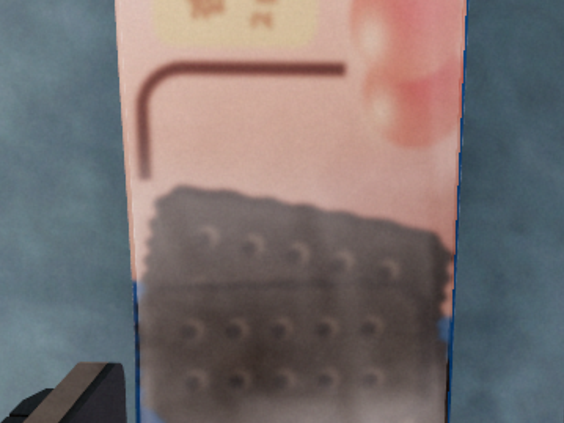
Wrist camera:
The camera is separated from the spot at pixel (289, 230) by 12.2 centimetres.
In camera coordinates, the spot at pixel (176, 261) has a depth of 12.4 centimetres.
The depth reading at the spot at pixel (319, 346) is 12.4 centimetres.
